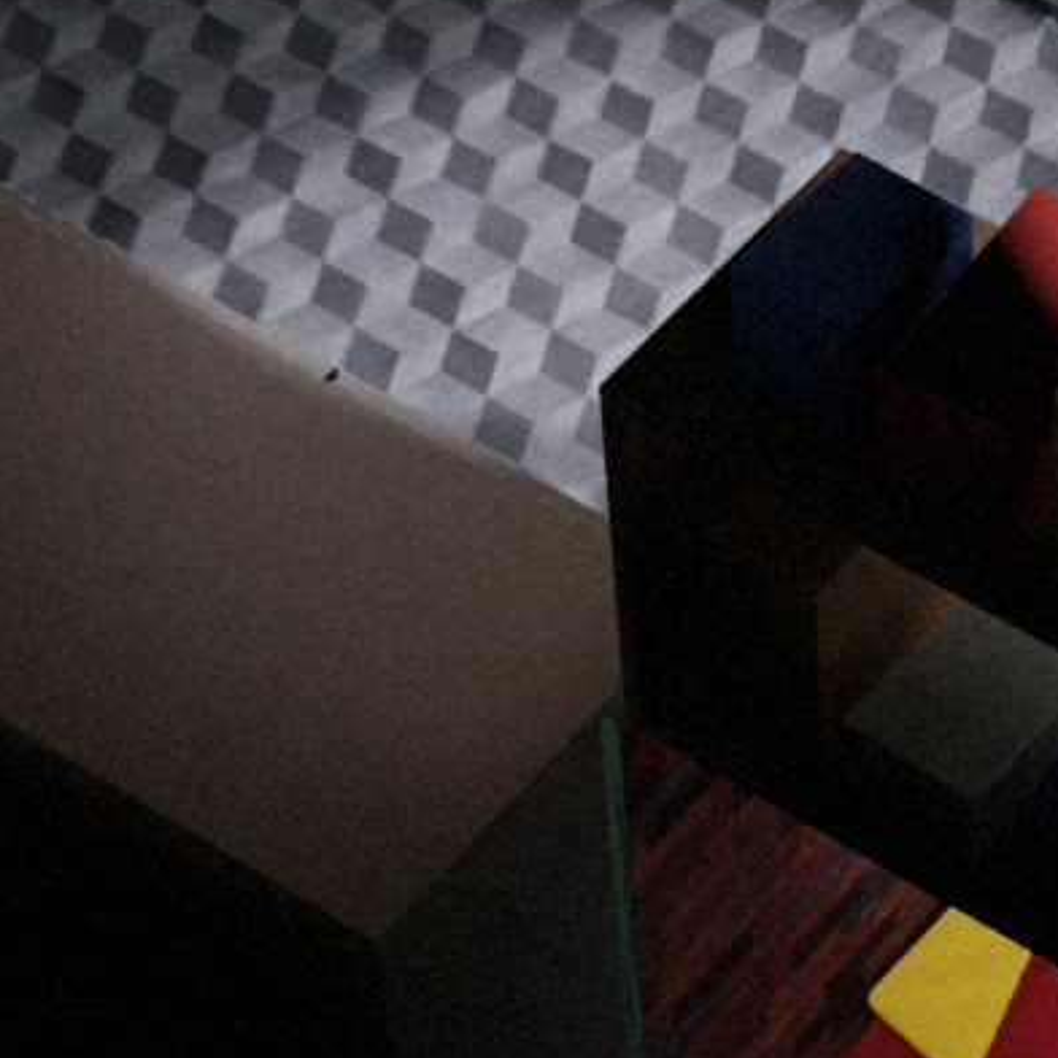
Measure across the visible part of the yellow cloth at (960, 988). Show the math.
Real size: about 10.0 cm
Opposite edges: (914, 947), (998, 1022)
Size in pixels = sqrt((998 - 914)^2 + (1022 - 947)^2) = 113 px
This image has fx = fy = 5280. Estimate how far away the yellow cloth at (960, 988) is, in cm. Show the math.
Depth = focal length * real size / size in pixels = 5280 * 10.0 / 113 = 467.3 cm
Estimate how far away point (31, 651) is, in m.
4.51
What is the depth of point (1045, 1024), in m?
4.45
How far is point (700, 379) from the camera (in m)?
3.53
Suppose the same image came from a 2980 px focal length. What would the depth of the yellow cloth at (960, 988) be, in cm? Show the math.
Depth = focal length * real size / size in pixels = 2980 * 10.0 / 113 = 263.7 cm
